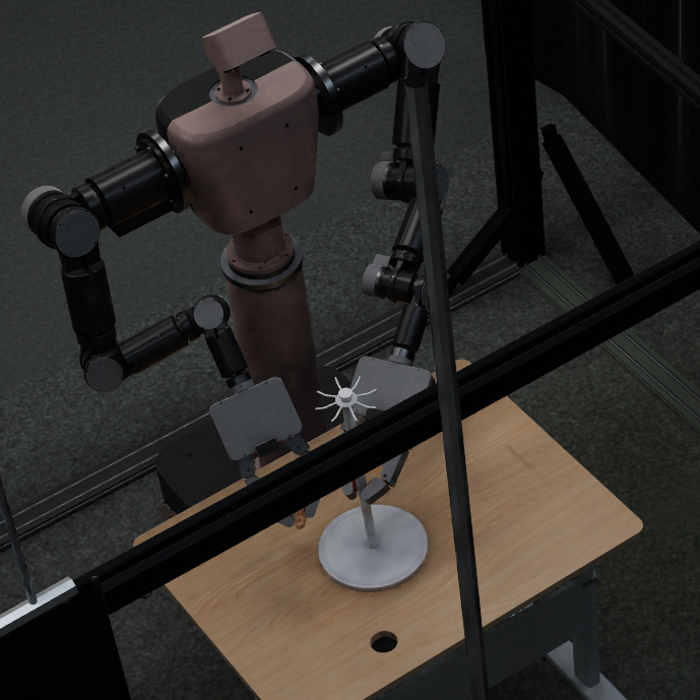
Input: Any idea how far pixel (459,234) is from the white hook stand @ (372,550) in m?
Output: 1.71
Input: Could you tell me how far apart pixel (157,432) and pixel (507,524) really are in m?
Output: 1.37
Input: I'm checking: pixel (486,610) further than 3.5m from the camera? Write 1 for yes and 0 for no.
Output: 1
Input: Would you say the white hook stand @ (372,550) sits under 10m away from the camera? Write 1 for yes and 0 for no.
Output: 1
